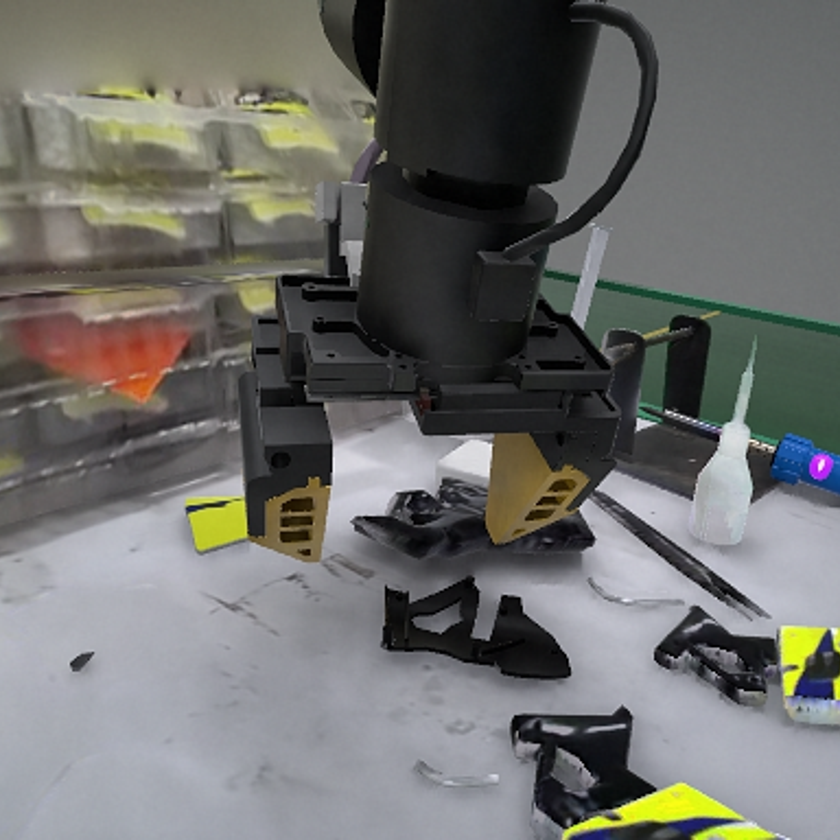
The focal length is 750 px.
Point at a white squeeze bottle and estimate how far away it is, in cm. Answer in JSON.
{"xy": [720, 473], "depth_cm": 37.9}
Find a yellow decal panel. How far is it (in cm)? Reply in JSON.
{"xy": [213, 532], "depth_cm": 33.7}
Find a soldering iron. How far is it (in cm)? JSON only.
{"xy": [819, 473], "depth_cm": 45.0}
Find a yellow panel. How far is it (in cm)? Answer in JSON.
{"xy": [827, 672], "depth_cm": 27.1}
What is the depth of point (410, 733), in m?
0.24
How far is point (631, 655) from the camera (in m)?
0.29
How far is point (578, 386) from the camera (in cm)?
24.0
